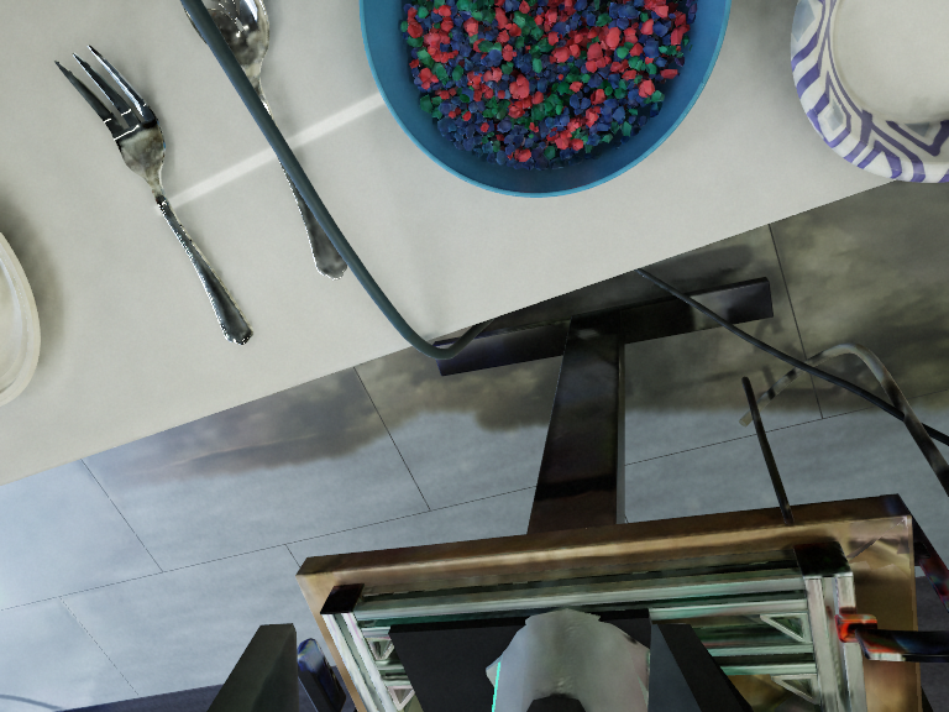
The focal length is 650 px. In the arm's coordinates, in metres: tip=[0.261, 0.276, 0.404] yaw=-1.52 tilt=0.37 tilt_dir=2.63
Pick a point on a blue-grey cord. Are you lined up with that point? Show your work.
Blue-grey cord: at (268, 130)
Where the gripper would land: (580, 229)
Offset right in the picture ≈ -0.160 m
Offset up in the picture ≈ 0.065 m
Picture right, in the arm's axes = (cos(yaw), sin(yaw)) = (cos(-1.52), sin(-1.52)) = (0.051, -0.999)
Picture up, in the arm's axes = (-sin(yaw), cos(yaw)) = (0.999, 0.051)
Move = offset right × picture right + offset up × picture up = -0.160 × (0.051, -0.999) + 0.065 × (0.999, 0.051) = (0.057, 0.163) m
Target = tip + move = (0.261, 0.276) + (0.057, 0.163) = (0.318, 0.439) m
Length of the move = √(0.057² + 0.163²) = 0.173 m
Lined up (within 0.02 m)? 0.173 ≥ 0.02, so no
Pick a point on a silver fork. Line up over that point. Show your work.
Silver fork: at (134, 145)
Where the gripper would land: (580, 229)
Offset right in the picture ≈ -0.306 m
Offset up in the picture ≈ 0.045 m
Picture right, in the arm's axes = (cos(yaw), sin(yaw)) = (cos(-1.52), sin(-1.52)) = (0.051, -0.999)
Picture up, in the arm's axes = (-sin(yaw), cos(yaw)) = (0.999, 0.051)
Move = offset right × picture right + offset up × picture up = -0.306 × (0.051, -0.999) + 0.045 × (0.999, 0.051) = (0.029, 0.308) m
Target = tip + move = (0.261, 0.276) + (0.029, 0.308) = (0.290, 0.584) m
Length of the move = √(0.029² + 0.308²) = 0.309 m
Lined up to begin with (within 0.02 m)? 0.309 ≥ 0.02, so no
